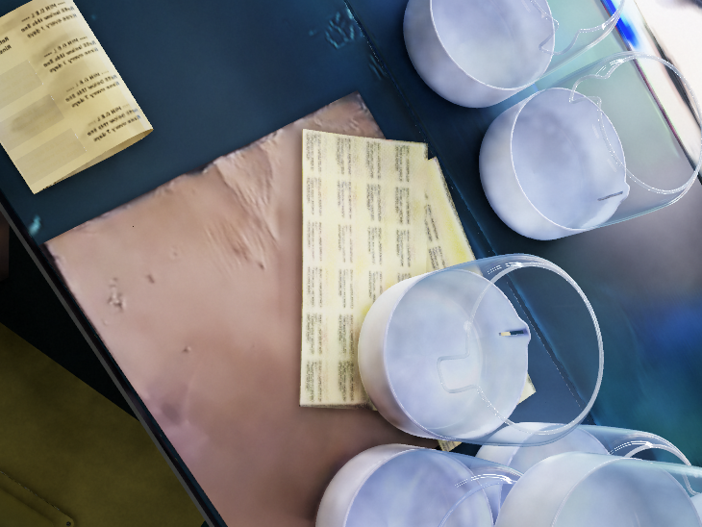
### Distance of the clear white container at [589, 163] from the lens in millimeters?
roughly 732 mm

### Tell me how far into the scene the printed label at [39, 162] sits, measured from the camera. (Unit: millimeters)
roughly 670 mm

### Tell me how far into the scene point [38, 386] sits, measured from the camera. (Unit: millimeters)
roughly 1057 mm

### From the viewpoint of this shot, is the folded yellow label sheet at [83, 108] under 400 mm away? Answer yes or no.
no

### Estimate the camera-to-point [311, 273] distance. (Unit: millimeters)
roughly 771 mm

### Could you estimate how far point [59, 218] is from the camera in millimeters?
roughly 681 mm

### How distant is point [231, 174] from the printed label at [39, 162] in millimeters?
roughly 184 mm

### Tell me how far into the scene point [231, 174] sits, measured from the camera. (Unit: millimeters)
roughly 756 mm

